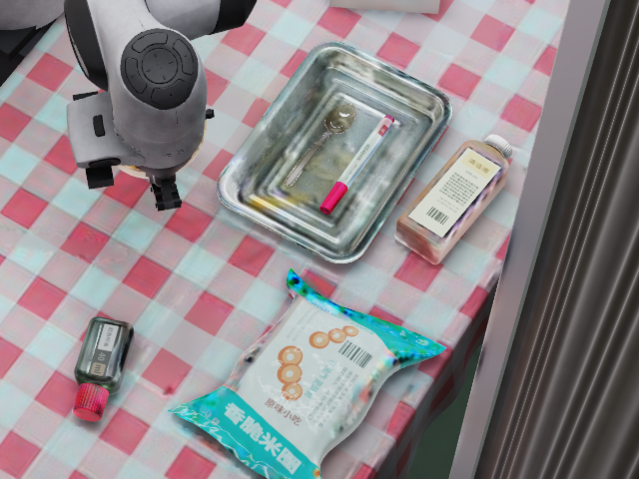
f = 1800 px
Q1. Point [317, 163] closer than point [112, 55]?
A1. no

Q2. Along the viewing direction, how far away is the spoon at [345, 119]? No need to be exact.
A2. around 2.0 meters

Q3. How far is point [290, 147] from me, looking through this camera? No need to be exact.
A3. around 2.0 meters

Q4. How far does the camera sit from point [409, 98]? No need to be exact.
A4. around 2.1 meters

Q5. Compute the norm of the vector from point [317, 163] to the black bottle at [104, 368]. No need to be exact.
A5. around 0.4 meters

